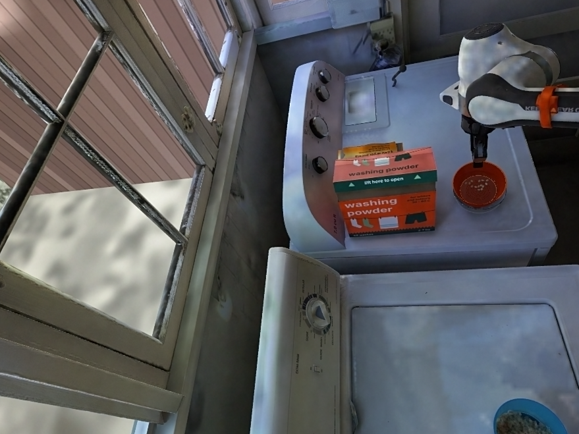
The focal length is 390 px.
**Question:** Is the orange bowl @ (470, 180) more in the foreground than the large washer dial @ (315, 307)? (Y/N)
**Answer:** N

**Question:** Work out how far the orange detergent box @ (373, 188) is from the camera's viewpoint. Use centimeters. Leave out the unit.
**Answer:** 89.7

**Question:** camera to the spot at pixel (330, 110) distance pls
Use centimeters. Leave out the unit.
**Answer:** 130.4

